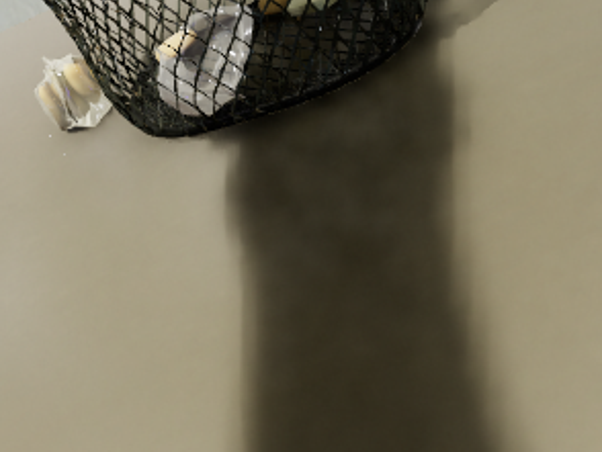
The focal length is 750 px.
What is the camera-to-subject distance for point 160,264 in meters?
0.275

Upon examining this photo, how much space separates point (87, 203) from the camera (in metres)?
0.323

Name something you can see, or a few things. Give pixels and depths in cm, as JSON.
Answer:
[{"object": "black mesh basket", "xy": [142, 78], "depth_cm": 39.1}]

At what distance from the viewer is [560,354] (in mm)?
200

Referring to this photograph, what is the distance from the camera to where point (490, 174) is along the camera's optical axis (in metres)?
0.260

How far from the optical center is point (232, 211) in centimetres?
28.7

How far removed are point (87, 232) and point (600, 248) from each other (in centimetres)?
19.1

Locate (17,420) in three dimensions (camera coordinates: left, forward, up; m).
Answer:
(0.093, 0.234, -0.064)

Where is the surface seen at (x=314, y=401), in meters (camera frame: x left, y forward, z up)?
(-0.003, 0.209, -0.049)

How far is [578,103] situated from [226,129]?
14.0 cm

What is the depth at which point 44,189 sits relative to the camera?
34.4 centimetres

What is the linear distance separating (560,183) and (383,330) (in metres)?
0.075

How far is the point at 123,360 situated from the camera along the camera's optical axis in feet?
0.793

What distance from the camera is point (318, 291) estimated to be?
24.1 centimetres
